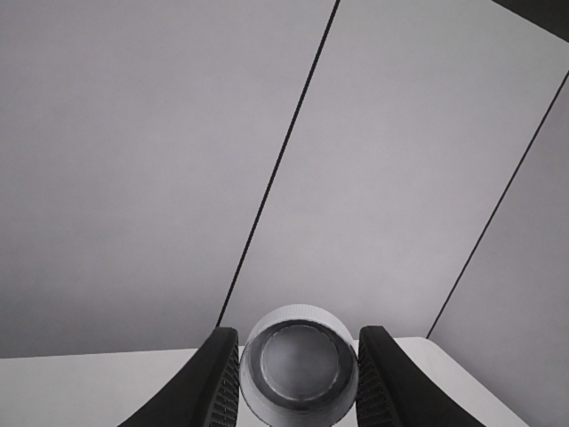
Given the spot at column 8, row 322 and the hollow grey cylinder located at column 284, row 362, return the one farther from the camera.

The spot at column 8, row 322.

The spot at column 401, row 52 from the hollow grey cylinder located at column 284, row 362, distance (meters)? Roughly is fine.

About 0.60 meters.

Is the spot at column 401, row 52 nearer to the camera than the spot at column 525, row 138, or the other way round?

The spot at column 401, row 52.

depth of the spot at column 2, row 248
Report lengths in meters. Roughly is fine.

About 0.52 meters.

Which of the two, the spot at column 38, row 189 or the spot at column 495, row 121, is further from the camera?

The spot at column 495, row 121.

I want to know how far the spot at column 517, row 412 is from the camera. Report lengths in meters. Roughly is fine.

About 0.75 meters.

